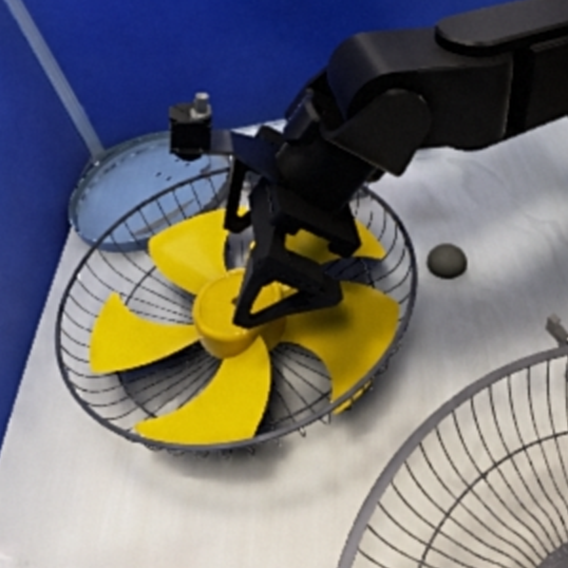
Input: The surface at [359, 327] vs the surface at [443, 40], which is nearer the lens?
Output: the surface at [443, 40]
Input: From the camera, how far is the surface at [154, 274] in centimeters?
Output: 59.8 cm
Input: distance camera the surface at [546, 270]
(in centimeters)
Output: 50.8 cm
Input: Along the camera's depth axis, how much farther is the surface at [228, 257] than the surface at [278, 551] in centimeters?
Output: 20.3 cm
